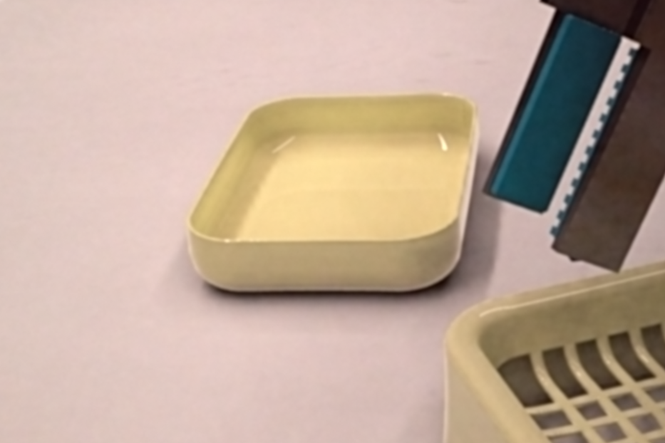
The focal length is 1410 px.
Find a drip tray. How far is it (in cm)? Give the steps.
Position in the image: (297, 209)
Endpoints: (201, 191), (470, 191)
Size in the image = 470 - 201 = 269 px
Real size ≈ 8.7 cm
Depth = focal length · real size / size in the image = 1410 · 8.7 / 269 = 45.6 cm
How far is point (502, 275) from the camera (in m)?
0.42
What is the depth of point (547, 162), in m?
0.35
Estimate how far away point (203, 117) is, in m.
0.57
